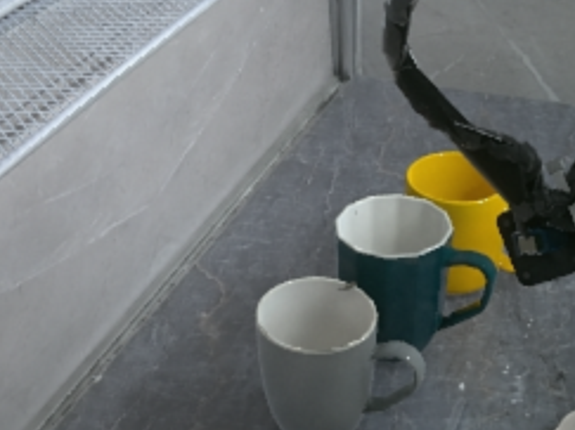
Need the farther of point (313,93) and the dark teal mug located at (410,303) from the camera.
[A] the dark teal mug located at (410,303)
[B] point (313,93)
[B]

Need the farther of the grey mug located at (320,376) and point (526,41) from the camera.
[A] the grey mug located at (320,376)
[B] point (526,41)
[B]

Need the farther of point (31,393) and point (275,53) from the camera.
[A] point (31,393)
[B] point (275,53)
[B]

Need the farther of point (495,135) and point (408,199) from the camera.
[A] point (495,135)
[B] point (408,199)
[B]

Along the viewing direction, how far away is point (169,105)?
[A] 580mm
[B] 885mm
[B]

